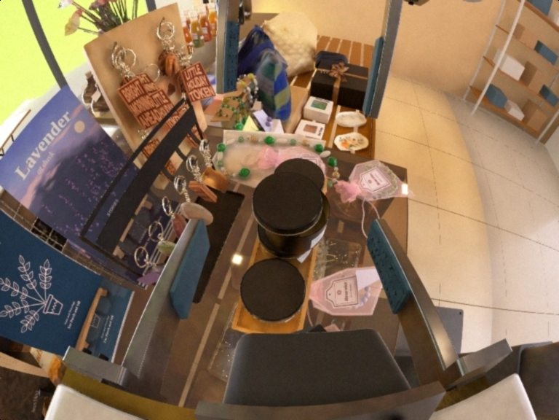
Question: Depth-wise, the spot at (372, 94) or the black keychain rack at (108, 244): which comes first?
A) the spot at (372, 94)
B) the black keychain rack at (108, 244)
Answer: A

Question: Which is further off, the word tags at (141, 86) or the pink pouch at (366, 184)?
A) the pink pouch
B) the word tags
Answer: A

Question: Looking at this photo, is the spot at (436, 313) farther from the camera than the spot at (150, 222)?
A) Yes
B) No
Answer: B

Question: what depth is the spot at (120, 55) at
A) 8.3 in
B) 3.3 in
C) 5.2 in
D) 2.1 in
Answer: A

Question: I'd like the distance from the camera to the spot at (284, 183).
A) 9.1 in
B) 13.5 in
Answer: A

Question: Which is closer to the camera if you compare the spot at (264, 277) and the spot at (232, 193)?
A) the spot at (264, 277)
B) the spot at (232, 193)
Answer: A

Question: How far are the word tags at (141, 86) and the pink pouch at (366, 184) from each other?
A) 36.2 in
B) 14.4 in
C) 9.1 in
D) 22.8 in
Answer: B

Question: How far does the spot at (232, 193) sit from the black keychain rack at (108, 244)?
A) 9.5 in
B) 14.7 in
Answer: A

